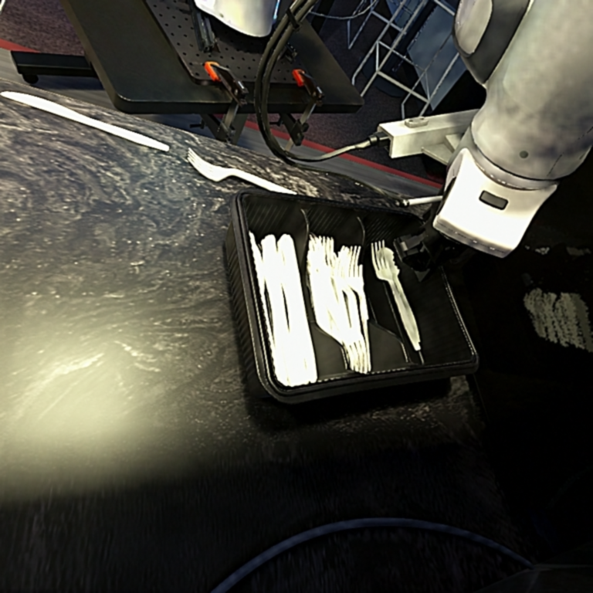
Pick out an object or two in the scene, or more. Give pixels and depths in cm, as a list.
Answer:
- plastic fork (323, 273): 42.9 cm
- power cord (328, 529): 33.1 cm
- white plastic knife (118, 132): 42.9 cm

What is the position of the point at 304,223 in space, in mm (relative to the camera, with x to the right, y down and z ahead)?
(10, -87, 410)

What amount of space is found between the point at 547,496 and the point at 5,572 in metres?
0.52

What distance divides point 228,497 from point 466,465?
0.32 metres

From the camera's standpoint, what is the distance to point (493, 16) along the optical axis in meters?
0.23

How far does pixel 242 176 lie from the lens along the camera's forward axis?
18.87 inches

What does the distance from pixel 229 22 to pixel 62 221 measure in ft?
1.83

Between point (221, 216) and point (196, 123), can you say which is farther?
point (196, 123)

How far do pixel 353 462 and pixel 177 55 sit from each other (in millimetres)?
730

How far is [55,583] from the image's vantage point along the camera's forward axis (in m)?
0.24

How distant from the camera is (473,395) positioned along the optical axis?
0.51 m

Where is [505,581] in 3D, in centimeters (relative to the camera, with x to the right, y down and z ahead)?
(23.8, 32.5, 39.1)

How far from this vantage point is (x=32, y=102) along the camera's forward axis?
395 millimetres

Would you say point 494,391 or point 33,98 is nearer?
point 33,98

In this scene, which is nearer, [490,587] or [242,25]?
[490,587]

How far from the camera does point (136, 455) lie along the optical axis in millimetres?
296

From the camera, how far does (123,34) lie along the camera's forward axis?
1.967ft

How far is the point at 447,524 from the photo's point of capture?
15.70 inches
